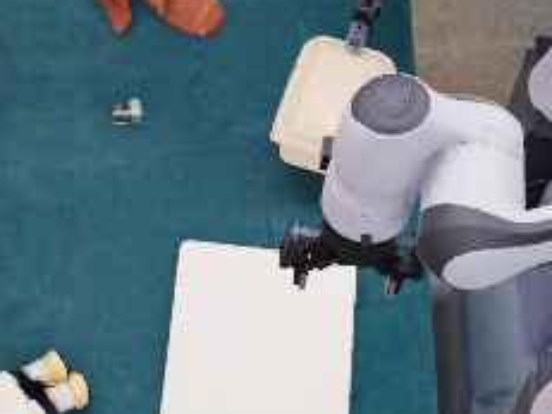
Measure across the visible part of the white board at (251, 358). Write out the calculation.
Physical size ≈ 22.0 cm
Edge pixels: (167, 350), (350, 368)
Size in the image = √((350 − 167)² + (368 − 350)²) = 184 px
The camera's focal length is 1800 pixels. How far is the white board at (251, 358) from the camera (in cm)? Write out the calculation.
Distance from the camera = focal length × physical size / size in the image = 1800 × 22.0 / 184 = 215.2 cm
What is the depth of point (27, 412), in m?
2.001
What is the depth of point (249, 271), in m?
2.221
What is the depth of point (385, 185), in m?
1.654
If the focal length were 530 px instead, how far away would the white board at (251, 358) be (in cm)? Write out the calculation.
Distance from the camera = focal length × physical size / size in the image = 530 × 22.0 / 184 = 63.4 cm
